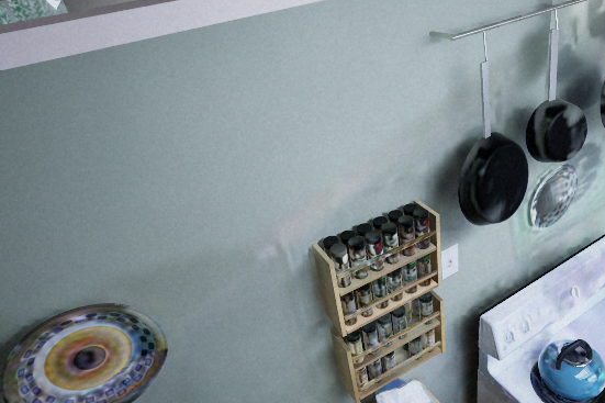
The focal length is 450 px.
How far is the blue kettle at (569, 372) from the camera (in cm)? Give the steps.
True size ≈ 18.6 cm
Edges: (552, 390), (593, 349)
Size in pixels = sqrt((593 - 552)^2 + (390 - 349)^2) = 58 px
Distance = focal length * true size / size in pixels = 450 * 18.6 / 58 = 144.3 cm
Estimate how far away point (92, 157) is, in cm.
79.8
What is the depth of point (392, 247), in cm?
114.7
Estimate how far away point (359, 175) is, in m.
1.131
